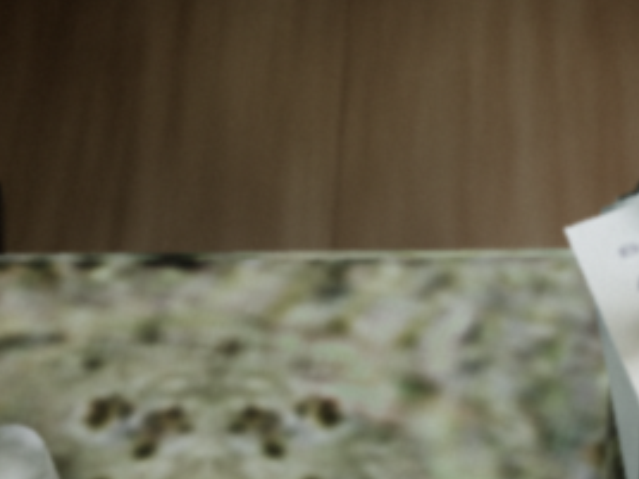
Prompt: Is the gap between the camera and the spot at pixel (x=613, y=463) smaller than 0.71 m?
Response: Yes.

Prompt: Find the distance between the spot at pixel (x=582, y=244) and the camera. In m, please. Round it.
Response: 0.33 m.

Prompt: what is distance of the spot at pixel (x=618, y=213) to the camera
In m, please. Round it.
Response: 0.33 m.

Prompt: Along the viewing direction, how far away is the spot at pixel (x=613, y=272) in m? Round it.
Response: 0.32 m.

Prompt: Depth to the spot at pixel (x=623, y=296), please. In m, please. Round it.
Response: 0.32 m.

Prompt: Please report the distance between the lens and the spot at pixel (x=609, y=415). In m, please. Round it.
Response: 0.34 m.

